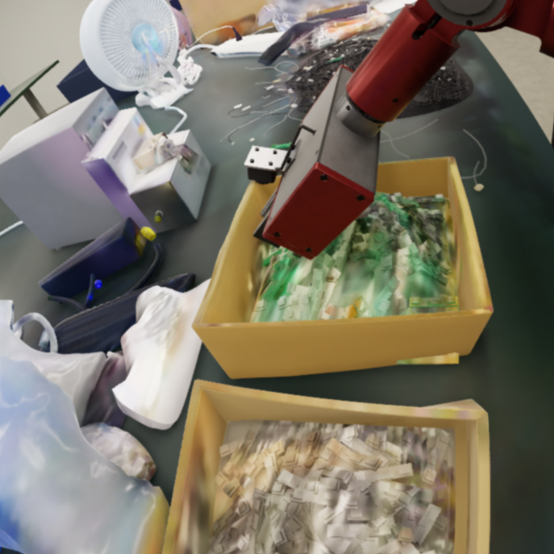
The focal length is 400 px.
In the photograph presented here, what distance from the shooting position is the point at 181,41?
113.2cm

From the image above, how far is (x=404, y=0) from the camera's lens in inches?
33.16

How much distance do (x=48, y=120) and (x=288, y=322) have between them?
485mm

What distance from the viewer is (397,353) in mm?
299

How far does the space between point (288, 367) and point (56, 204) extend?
43.4cm

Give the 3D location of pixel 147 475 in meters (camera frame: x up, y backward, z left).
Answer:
(-0.178, -0.317, 0.117)

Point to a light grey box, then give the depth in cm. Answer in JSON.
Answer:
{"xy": [113, 189], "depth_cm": 47.0}

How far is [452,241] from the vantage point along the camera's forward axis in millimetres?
348

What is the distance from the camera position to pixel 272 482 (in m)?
0.25

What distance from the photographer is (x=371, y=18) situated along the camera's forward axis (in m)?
0.77

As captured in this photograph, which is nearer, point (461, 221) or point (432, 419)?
point (432, 419)

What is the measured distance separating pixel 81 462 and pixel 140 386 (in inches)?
3.55

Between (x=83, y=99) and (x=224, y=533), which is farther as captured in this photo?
(x=83, y=99)

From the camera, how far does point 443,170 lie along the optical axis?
0.37 meters

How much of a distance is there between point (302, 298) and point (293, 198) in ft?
0.34

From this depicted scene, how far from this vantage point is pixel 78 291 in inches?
20.30

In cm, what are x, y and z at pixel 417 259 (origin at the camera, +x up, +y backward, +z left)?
(1.5, -32.4, -11.8)

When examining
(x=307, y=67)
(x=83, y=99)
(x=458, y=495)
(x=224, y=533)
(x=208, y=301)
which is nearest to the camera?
(x=458, y=495)
